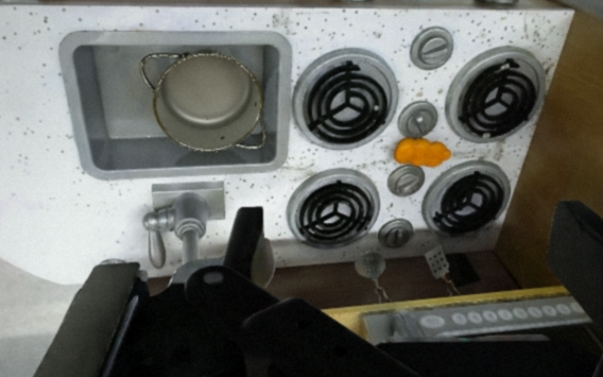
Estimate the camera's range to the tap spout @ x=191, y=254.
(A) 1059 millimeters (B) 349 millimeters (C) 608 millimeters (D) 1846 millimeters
C
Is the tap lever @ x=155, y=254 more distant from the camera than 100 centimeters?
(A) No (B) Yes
A
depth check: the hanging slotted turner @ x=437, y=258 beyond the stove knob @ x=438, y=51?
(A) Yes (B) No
A
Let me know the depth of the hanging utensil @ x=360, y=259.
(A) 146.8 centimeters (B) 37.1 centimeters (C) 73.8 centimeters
C
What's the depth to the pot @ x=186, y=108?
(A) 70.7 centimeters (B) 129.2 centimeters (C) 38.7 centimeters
A
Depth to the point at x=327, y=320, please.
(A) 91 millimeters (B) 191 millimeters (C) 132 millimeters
A
